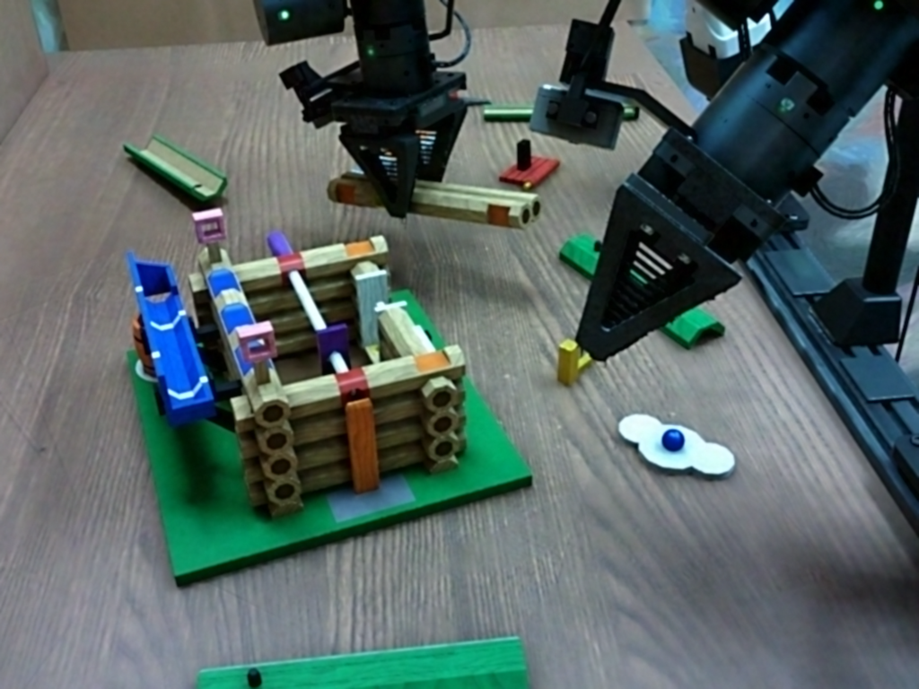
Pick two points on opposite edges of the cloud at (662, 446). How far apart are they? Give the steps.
Physical size ≈ 7.9 cm
Opposite edges: (619, 432), (733, 469)
Size in pixels = √((733 − 619)² + (469 − 432)²) = 120 px
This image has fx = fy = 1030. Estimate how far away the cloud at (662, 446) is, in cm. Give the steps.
Depth = focal length × physical size / size in pixels = 1030 × 7.9 / 120 = 67.8 cm
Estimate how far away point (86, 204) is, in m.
1.028
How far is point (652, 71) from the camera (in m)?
1.301
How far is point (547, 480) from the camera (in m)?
0.679
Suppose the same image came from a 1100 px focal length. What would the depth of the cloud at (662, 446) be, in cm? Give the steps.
Depth = focal length × physical size / size in pixels = 1100 × 7.9 / 120 = 72.4 cm
